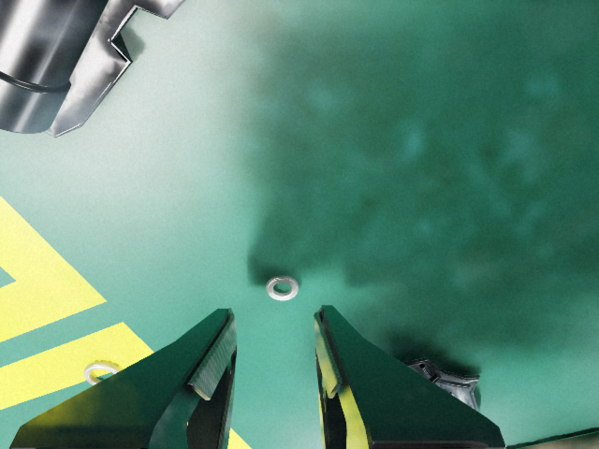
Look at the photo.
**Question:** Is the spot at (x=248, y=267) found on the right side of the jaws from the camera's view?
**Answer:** No

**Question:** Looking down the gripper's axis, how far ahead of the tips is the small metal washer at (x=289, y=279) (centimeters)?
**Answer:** 1.6 cm

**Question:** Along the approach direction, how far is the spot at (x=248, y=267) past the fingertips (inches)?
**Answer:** 0.7 in

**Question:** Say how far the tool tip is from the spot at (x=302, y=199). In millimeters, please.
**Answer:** 40 mm

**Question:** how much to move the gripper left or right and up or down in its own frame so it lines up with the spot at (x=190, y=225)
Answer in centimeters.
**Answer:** Left 2.6 cm; up 2.8 cm

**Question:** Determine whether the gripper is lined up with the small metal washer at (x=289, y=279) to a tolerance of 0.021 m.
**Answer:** Yes

